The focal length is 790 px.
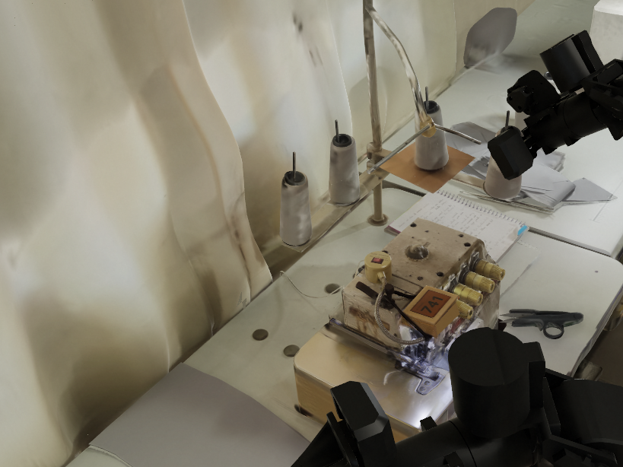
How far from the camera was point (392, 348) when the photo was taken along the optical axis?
3.394 ft

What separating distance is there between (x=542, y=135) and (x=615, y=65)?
13.4 centimetres

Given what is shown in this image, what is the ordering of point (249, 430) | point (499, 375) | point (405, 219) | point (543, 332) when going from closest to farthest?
point (499, 375), point (249, 430), point (543, 332), point (405, 219)

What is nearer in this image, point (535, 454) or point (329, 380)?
point (535, 454)

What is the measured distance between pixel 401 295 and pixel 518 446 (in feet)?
1.349

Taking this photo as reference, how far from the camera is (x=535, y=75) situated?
1.120 meters

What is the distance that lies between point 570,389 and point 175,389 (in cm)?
71.5

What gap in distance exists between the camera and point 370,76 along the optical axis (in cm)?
129.9

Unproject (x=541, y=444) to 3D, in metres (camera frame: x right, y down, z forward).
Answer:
(0.169, 0.156, 0.582)

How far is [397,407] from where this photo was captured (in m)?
1.013

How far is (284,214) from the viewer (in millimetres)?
1212

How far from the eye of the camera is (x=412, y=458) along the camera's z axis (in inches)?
23.69

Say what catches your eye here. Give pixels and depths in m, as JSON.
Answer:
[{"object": "dark gray thread snips", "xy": [532, 320], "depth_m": 1.233}, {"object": "metal thread stand", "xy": [372, 174], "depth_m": 1.388}]

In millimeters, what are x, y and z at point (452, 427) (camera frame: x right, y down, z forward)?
(111, 152, 617)

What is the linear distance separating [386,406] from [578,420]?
0.436 meters

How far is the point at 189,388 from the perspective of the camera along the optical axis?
1196 millimetres

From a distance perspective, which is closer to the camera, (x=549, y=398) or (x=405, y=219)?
(x=549, y=398)

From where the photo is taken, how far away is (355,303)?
102.9cm
